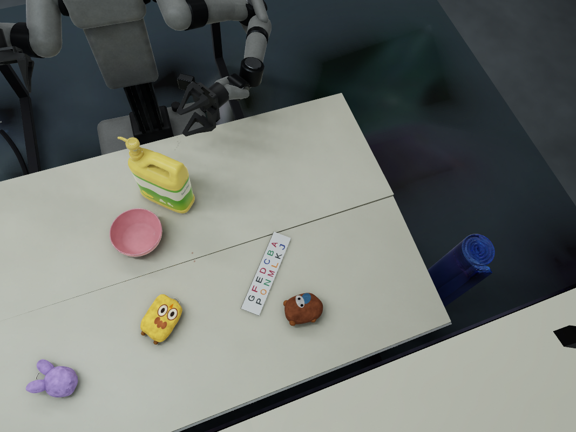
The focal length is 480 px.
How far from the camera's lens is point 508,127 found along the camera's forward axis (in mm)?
2482

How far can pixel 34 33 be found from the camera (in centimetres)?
124.5

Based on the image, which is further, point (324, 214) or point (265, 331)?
point (324, 214)

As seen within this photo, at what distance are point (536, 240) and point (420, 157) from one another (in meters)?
0.659

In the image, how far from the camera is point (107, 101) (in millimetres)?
2400

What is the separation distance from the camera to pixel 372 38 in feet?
8.816

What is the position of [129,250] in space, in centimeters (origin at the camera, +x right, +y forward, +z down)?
(-42.1, 128.7, 9.1)

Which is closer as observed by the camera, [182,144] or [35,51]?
[35,51]

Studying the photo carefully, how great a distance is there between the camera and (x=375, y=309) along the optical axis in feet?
4.144

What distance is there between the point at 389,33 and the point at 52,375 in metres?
2.399

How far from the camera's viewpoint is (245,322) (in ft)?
4.034

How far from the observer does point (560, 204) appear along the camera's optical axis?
2.305 metres

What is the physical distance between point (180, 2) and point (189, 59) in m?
1.310

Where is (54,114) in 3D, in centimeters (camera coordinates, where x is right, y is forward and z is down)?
(-113.0, 234.9, -49.3)

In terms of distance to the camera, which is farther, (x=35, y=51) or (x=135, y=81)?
(x=135, y=81)

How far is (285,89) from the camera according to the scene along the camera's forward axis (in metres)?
2.499

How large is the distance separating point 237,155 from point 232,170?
54 mm

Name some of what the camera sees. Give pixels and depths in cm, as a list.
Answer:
- brown plush toy [297, 315]: 119.8 cm
- yellow bottle [169, 184]: 120.1 cm
- purple plush toy [66, 376]: 110.8 cm
- white strip [279, 248]: 131.6 cm
- yellow plush toy [155, 321]: 117.7 cm
- pink bowl [144, 228]: 131.8 cm
